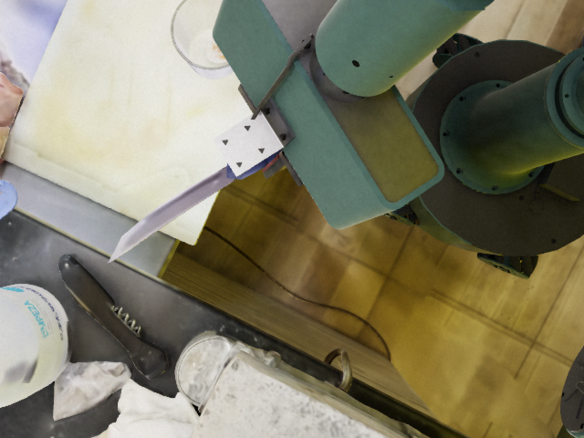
Could you check if the small crumpled plastic wrapper at x=70, y=400 is closer to the camera than 300 millimeters? -> no
Depth estimate for point x=458, y=232, please. Use mm. -> 1286
Does point x=199, y=220 lie beyond 1000 millimeters of the camera? -> no
Work out whether the knife at x=209, y=184 or the black corkscrew at x=77, y=281 is the more distant one. -> black corkscrew
checking depth order, point x=132, y=62 or point x=307, y=139 nearer the camera? -> point x=307, y=139
